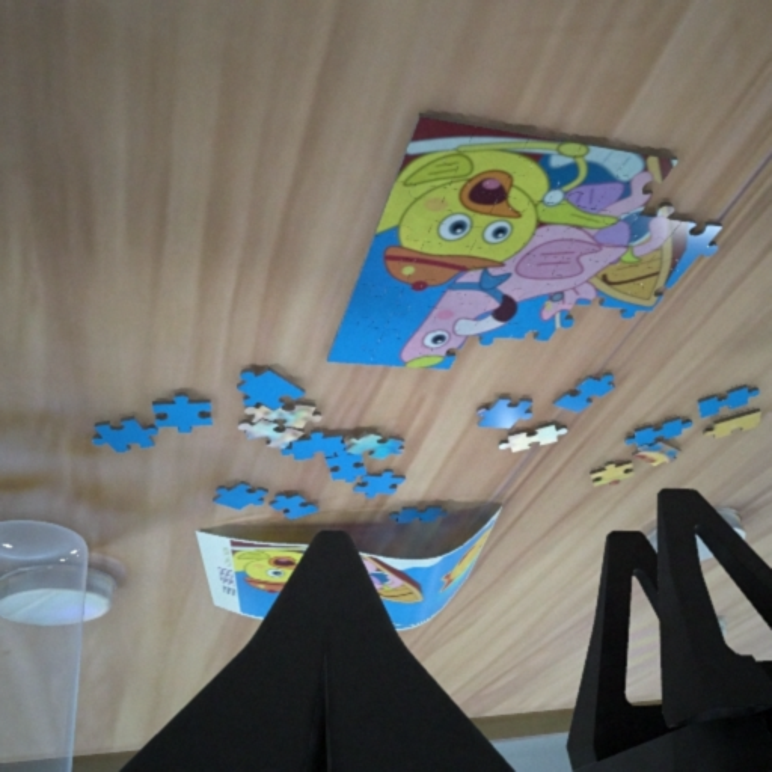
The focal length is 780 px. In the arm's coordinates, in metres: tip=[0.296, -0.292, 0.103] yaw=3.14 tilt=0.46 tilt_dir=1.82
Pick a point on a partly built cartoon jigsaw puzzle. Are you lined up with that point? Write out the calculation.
Partly built cartoon jigsaw puzzle: pixel (465, 275)
Spot straight below the gripper: (281, 80)
Gap right in the image ≈ 0.052 m
Gap up in the image ≈ -0.069 m
Image right, in the arm's axes = (cos(yaw), sin(yaw)) = (cos(3.14), sin(3.14)) = (-1.000, 0.002)
Image up, in the arm's axes = (-sin(yaw), cos(yaw)) = (-0.002, -1.000)
Move = gap right × image right + gap up × image up = 0.052 × (-1.000, 0.002) + (-0.069) × (-0.002, -1.000) = (-0.052, 0.069) m
Target = tip + move = (0.296, -0.292) + (-0.052, 0.069) = (0.244, -0.223) m
Length of the move = √((-0.052)² + 0.069²) = 0.086 m
Lined up (within 0.02 m)? 0.086 ≥ 0.02, so no
